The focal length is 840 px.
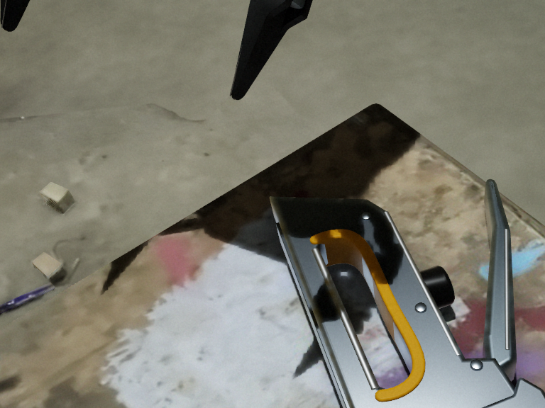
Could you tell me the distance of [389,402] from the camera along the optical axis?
1.129 ft

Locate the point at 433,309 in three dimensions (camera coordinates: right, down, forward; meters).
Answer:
(0.070, 0.046, 0.368)

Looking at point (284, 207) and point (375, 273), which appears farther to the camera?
point (284, 207)

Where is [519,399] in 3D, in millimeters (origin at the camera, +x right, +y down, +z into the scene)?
(98, 78, 334)

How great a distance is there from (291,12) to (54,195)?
91.1 centimetres

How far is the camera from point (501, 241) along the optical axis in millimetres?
386

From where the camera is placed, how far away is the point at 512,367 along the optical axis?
349 millimetres

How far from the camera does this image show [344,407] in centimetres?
35.6

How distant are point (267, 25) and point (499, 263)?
0.549 feet

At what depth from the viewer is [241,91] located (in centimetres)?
28.7

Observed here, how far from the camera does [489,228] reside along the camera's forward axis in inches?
15.91

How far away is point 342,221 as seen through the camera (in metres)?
0.406

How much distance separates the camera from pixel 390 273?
0.383 metres

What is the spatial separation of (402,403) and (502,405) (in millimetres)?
39

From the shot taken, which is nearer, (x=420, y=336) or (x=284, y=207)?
(x=420, y=336)

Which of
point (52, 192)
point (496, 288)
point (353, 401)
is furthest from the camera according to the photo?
point (52, 192)

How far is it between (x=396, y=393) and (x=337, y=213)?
0.100 meters
